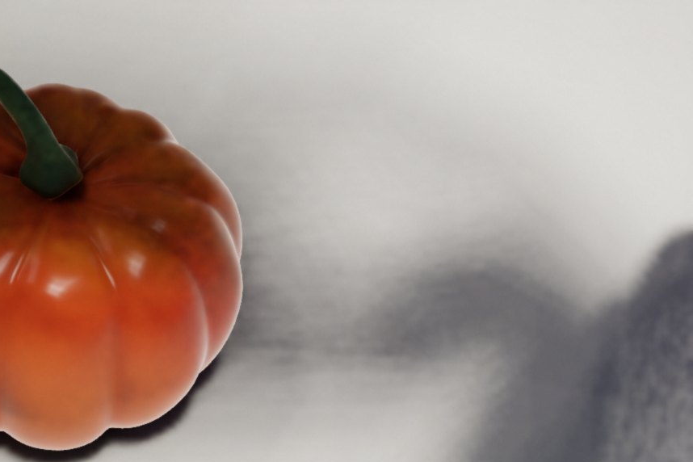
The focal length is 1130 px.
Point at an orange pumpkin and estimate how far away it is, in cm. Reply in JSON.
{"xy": [33, 331], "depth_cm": 23.0}
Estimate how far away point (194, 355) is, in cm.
24.9
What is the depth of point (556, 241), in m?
0.326
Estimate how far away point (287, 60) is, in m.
0.369
